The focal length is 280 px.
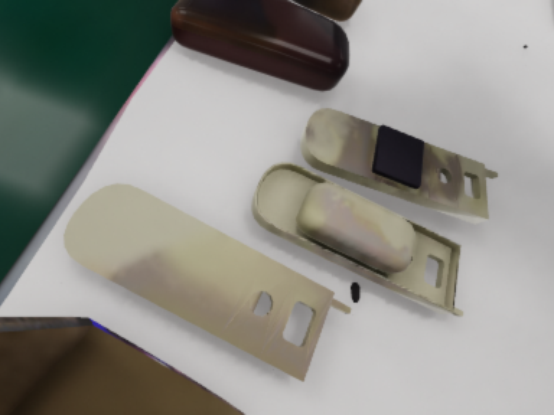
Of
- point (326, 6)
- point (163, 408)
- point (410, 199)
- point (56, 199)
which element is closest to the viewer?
point (163, 408)

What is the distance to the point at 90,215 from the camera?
98mm

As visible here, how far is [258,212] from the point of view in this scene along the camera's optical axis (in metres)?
0.12

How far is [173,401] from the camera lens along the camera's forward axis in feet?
0.31

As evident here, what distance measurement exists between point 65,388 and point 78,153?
9.5 centimetres

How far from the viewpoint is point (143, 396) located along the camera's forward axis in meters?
0.09

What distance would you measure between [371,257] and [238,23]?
0.428ft

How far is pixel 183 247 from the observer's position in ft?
0.34

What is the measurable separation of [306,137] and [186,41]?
84mm

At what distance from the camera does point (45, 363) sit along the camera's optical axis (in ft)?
0.27

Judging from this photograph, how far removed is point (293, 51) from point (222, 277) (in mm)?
118

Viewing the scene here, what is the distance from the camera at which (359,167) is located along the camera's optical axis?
13.6 centimetres

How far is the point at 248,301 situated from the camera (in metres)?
0.10

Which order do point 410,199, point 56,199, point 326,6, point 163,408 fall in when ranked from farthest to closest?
point 326,6 > point 410,199 > point 56,199 > point 163,408

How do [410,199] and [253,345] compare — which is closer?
[253,345]

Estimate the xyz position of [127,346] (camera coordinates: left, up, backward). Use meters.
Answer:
(0.052, -0.048, -0.095)

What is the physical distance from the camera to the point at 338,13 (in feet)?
0.61

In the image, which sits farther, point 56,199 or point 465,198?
point 465,198

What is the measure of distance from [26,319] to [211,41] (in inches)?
5.59

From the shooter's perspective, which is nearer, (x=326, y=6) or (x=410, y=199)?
(x=410, y=199)

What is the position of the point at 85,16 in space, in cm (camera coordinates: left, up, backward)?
(10.8, 10.8, -15.4)

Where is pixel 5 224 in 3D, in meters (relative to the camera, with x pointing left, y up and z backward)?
(0.111, -0.007, -0.109)

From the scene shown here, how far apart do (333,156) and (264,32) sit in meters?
0.07
